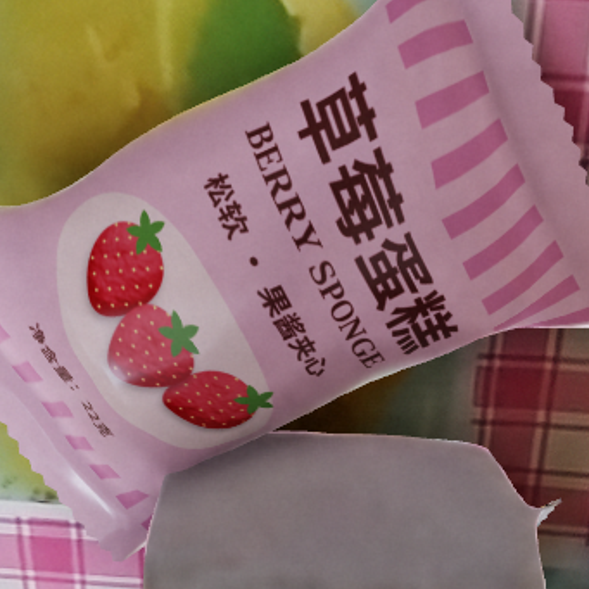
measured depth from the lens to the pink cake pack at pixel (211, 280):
3.0 in
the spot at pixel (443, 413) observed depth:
4.6 in
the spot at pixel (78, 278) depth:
3.1 in
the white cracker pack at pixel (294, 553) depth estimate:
3.0 in
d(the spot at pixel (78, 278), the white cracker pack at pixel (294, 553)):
1.8 in
